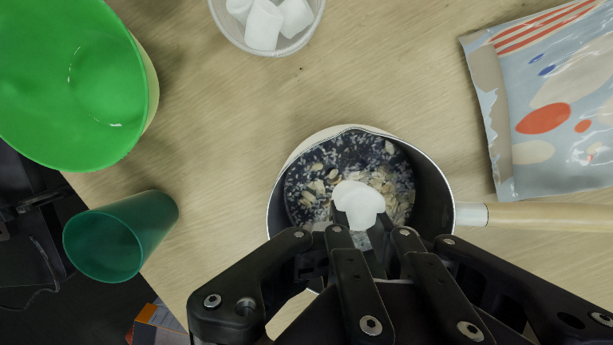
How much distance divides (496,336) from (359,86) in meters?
0.237

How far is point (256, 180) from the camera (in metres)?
0.301

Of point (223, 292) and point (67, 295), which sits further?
point (67, 295)

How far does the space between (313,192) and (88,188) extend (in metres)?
0.275

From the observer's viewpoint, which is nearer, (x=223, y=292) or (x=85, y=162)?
(x=223, y=292)

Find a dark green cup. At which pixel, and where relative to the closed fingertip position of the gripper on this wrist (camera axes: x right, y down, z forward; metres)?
[132,237], offset (-0.232, 0.048, 0.131)

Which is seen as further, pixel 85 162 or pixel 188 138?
pixel 188 138

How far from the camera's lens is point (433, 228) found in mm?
252

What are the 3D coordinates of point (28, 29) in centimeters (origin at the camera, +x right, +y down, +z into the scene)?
(-24.9, -12.8, 23.0)

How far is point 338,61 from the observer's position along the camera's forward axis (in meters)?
0.261

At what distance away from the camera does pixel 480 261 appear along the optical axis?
10.2cm

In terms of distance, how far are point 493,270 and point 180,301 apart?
15.07 inches

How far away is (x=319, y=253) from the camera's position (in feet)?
0.377

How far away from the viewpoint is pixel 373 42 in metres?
0.254

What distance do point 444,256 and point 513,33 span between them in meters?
0.232

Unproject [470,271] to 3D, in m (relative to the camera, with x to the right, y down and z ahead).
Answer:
(0.072, 0.043, 0.113)

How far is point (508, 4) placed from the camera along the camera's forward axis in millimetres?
240

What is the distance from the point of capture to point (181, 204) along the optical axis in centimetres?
31.4

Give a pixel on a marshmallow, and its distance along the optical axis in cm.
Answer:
(354, 204), 14.5 cm
